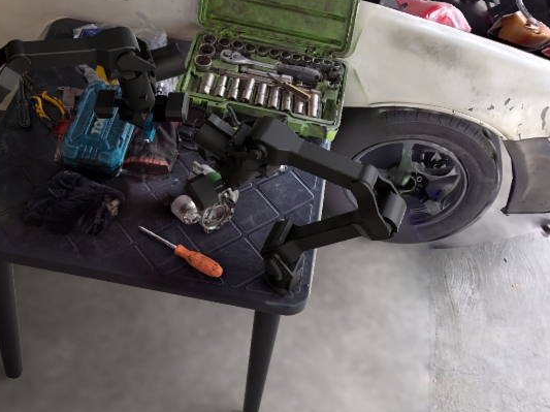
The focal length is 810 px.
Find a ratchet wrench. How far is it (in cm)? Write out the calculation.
Position in the image: (231, 58)
Edge pixels: (220, 54), (321, 78)
Apparent size = √((321 - 220)² + (78 - 54)²) = 104 px
Actual size ≈ 25.5 cm
Depth = focal length · actual size / apparent size = 810 · 25.5 / 104 = 198.6 cm
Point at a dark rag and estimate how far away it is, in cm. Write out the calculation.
Position in the image: (94, 208)
Edge pixels: (34, 190), (110, 221)
Apparent size = √((110 - 34)² + (221 - 190)²) = 82 px
Actual size ≈ 17.5 cm
Depth = focal length · actual size / apparent size = 810 · 17.5 / 82 = 172.9 cm
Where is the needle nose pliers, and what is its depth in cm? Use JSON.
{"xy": [35, 96], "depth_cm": 186.0}
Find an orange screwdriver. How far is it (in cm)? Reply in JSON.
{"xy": [206, 265], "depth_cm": 163.7}
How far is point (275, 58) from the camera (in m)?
2.036
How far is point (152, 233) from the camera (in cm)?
168.0
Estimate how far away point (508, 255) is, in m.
2.712
